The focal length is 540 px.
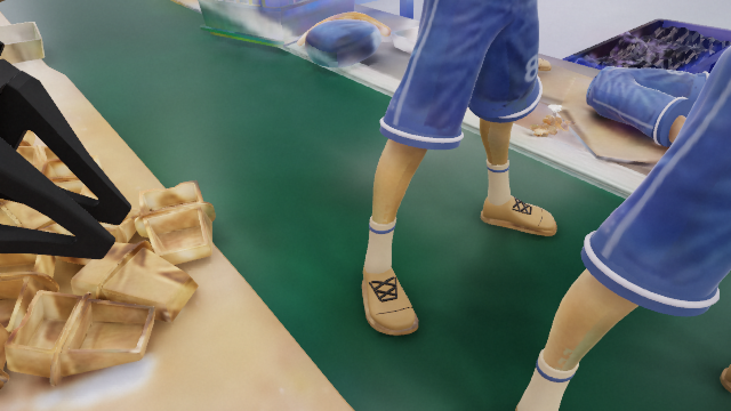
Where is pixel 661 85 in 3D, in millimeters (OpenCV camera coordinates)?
(388, -158, 705)

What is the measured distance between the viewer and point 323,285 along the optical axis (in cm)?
48.1

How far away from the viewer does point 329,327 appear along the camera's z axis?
438mm

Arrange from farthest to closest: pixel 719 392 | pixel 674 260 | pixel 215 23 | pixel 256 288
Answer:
1. pixel 215 23
2. pixel 256 288
3. pixel 719 392
4. pixel 674 260

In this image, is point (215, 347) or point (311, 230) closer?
point (215, 347)

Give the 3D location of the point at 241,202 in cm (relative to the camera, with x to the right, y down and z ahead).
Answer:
(-13.9, -0.3, 60.3)

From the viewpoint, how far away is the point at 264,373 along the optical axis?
0.387 meters

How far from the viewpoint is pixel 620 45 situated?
4.338 ft

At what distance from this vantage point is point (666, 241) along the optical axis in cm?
23.0

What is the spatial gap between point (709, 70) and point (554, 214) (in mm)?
929

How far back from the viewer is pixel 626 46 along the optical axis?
131.4cm

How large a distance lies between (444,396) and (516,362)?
0.211ft

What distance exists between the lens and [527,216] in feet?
1.761

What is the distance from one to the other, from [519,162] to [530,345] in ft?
0.989

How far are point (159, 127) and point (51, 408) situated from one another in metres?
0.494

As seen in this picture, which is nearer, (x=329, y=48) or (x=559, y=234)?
(x=559, y=234)

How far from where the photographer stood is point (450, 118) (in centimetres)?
37.4
